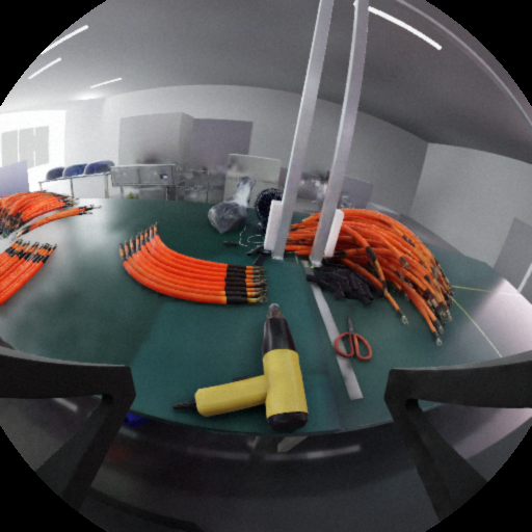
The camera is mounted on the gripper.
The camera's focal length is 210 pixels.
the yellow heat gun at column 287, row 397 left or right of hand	Right.
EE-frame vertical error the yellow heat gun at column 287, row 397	Down: 14 centimetres.
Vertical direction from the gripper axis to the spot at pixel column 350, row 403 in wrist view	Down.
